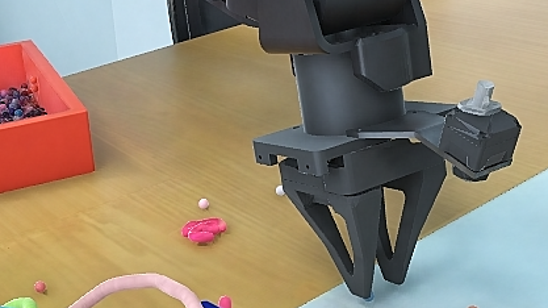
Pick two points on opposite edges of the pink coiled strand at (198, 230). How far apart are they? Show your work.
Physical size ~ 3.0 cm
Edge pixels: (181, 230), (224, 230)
Size in pixels = 224 - 181 = 43 px
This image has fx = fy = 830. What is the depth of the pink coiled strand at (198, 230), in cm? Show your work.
Distance = focal length * physical size / size in pixels = 830 * 3.0 / 43 = 57.9 cm
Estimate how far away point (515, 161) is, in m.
0.65
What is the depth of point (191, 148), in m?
0.72
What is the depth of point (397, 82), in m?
0.43
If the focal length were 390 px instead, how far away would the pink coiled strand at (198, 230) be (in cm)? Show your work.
Distance = focal length * physical size / size in pixels = 390 * 3.0 / 43 = 27.2 cm
